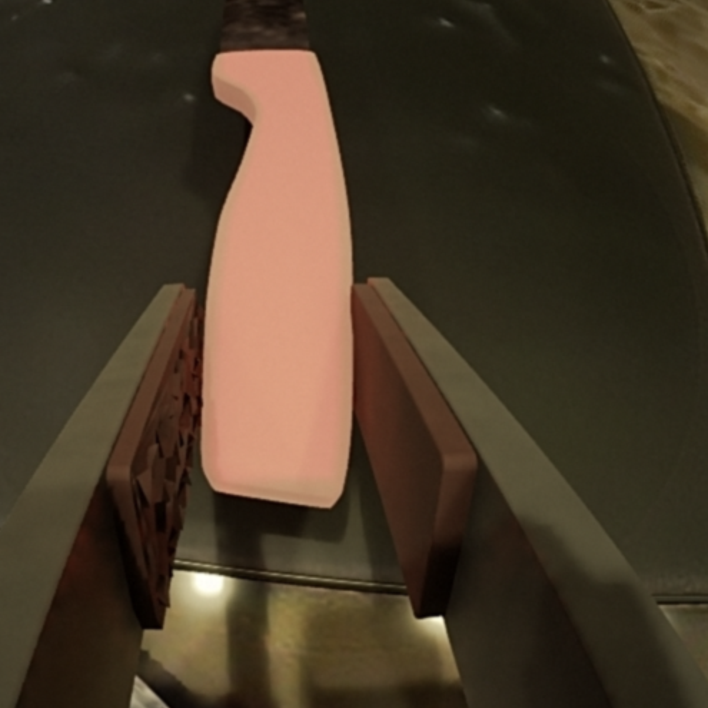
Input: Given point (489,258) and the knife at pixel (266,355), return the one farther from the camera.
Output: point (489,258)
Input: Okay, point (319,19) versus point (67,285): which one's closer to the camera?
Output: point (67,285)
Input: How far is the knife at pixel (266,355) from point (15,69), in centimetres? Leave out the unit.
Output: 17.7
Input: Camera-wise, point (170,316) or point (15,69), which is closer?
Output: point (170,316)
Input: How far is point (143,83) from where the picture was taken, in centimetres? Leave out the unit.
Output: 17.4
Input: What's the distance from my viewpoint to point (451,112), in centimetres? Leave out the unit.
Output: 18.2
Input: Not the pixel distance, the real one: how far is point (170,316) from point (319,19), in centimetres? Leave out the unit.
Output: 17.3
